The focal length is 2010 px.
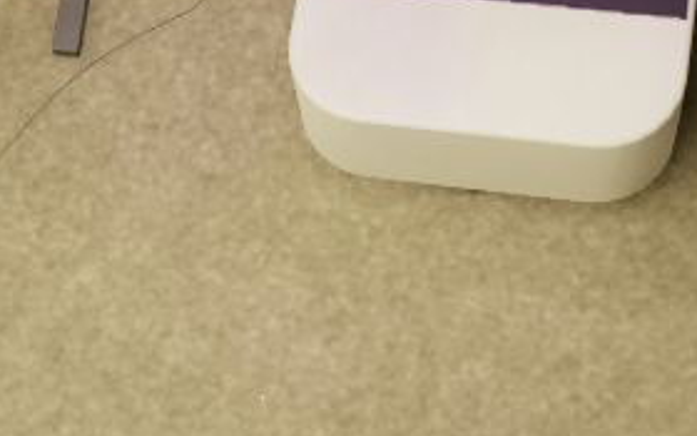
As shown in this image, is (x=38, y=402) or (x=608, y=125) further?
(x=38, y=402)

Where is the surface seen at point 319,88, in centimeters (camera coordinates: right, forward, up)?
(-4.7, 330.2, 21.2)

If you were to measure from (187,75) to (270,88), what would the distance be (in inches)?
6.05

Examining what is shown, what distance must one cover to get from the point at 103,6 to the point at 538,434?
3.715 feet

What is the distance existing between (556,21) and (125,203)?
832 mm

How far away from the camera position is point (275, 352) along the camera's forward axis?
11.334 ft

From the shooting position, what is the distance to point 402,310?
11.370 ft

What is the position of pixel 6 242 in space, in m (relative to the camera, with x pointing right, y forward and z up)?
(-0.612, 3.562, -0.044)

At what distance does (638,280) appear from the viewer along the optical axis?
3455 millimetres

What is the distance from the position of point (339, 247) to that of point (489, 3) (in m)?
0.505

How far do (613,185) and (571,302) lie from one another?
21.5 centimetres

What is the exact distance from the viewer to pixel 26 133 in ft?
11.923

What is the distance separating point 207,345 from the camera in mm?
3468

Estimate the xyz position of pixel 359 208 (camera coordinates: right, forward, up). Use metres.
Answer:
(0.019, 3.537, 0.017)

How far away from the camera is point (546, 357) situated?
3.418 meters

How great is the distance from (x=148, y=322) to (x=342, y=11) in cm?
64.0

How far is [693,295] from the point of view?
343.9cm

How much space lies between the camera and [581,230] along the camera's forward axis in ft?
11.461

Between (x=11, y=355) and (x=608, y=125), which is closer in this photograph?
(x=608, y=125)

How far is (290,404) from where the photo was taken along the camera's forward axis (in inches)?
134.65

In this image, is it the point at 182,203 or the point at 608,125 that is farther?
the point at 182,203
